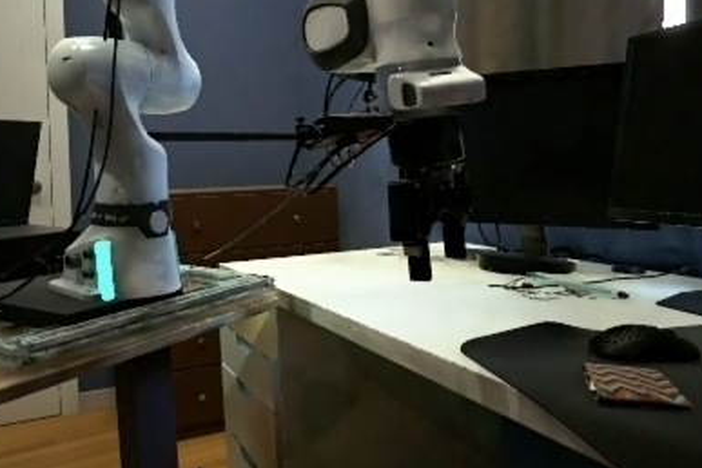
> How wide is the computer mouse at pixel (626, 338), so I know how far to open the claw?
1) 0.4 in 2) 0.2 in 3) 1.8 in 4) 0.9 in
3)
